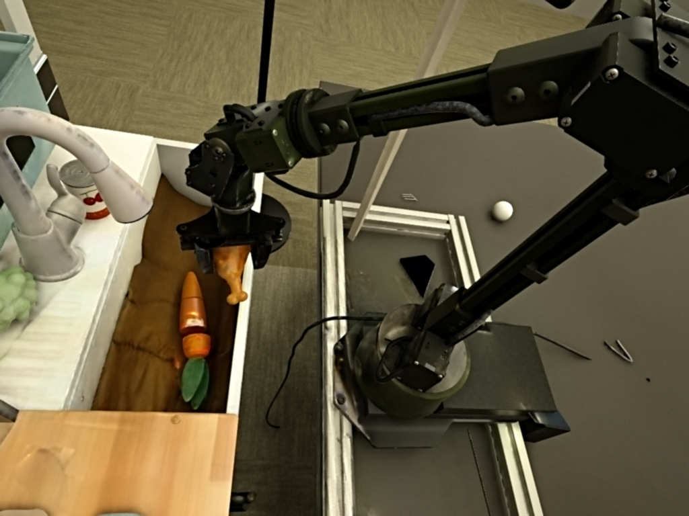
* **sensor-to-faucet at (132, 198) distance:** 36 centimetres.
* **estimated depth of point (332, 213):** 61 centimetres.
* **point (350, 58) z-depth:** 189 centimetres.
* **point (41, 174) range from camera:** 51 centimetres.
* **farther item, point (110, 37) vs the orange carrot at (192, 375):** Point (110, 37).
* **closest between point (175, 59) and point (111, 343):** Point (111, 343).
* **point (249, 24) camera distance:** 185 centimetres.
